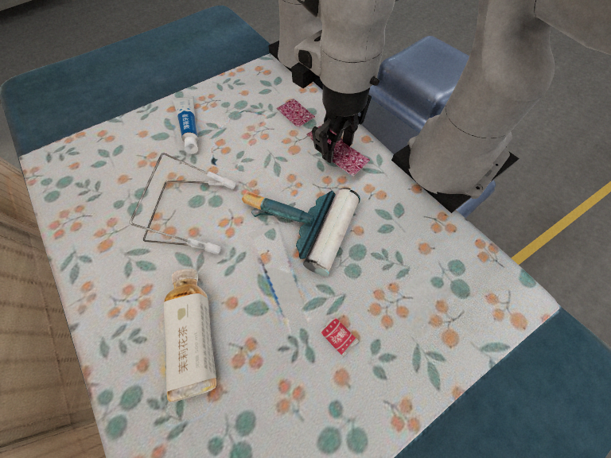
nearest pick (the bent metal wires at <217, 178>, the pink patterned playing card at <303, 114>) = the bent metal wires
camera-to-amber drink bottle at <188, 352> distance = 37.8cm
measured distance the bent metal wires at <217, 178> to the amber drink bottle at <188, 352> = 32.0cm
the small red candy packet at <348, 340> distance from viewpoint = 42.4cm
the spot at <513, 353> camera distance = 42.0cm
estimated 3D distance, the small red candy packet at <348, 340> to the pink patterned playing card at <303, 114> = 52.0cm
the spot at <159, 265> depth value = 48.8cm
